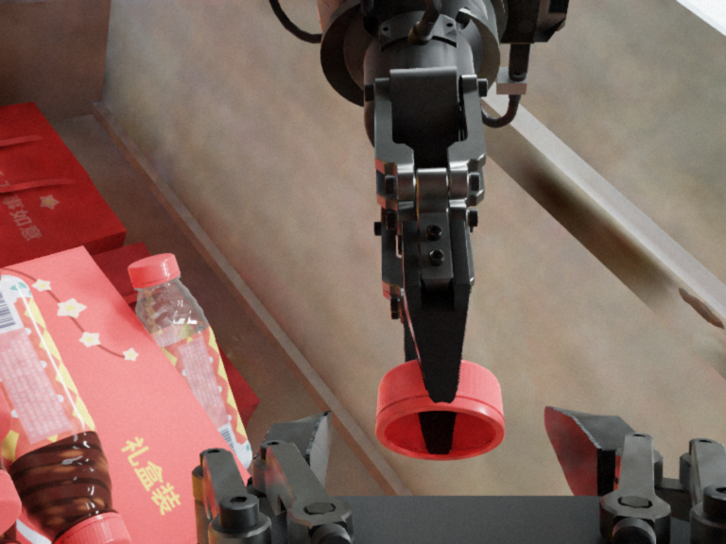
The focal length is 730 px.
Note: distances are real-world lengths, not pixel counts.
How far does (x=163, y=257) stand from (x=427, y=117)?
0.398 m

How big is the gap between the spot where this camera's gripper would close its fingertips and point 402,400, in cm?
2.2

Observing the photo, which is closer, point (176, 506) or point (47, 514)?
point (47, 514)

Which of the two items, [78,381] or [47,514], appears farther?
[78,381]

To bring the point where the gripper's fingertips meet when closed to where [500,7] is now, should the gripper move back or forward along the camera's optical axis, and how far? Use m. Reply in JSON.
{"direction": "forward", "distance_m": 0.112}

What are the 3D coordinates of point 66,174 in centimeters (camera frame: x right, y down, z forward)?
(-41.9, -13.8, 102.4)

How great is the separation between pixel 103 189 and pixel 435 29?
101.4cm

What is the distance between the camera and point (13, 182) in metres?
0.984

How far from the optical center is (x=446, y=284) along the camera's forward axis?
22.2cm

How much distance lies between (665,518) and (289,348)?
3.218ft

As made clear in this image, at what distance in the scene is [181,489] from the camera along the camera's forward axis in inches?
20.30

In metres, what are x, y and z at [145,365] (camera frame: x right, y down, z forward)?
(-0.172, 0.073, 0.572)

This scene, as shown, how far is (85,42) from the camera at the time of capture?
3.931 ft

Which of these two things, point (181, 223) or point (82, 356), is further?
point (181, 223)

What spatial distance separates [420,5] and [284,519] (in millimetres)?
242

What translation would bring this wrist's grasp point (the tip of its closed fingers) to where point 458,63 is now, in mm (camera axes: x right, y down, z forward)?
(16, -133, 68)

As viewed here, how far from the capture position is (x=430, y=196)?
234 millimetres

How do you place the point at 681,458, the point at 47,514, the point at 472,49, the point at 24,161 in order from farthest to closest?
the point at 24,161, the point at 47,514, the point at 472,49, the point at 681,458

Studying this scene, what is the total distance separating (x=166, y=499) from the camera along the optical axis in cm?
50.7

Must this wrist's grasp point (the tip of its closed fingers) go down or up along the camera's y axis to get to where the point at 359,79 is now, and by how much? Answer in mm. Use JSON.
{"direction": "up", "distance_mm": 137}

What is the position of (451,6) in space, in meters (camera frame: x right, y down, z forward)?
(0.038, -0.114, 0.312)

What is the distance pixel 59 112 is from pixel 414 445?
1211mm

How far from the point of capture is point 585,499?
13.7 cm

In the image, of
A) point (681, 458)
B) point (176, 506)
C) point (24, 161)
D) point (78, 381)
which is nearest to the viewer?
point (681, 458)

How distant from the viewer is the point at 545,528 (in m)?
0.125

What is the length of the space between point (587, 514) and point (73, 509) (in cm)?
34.8

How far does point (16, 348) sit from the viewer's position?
45.1cm
